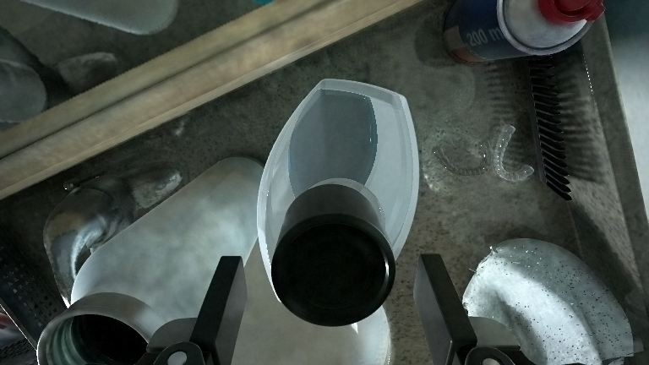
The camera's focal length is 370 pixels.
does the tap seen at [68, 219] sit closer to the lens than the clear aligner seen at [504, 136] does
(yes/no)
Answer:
yes
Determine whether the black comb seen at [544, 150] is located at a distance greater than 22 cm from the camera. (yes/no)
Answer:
yes
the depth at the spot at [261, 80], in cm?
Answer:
Somewhere near 35.8 cm.
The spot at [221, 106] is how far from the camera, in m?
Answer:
Its depth is about 0.364 m.
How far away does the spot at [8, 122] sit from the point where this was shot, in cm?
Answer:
I'd say 16.4 cm.
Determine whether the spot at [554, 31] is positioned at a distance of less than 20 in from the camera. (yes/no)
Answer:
yes
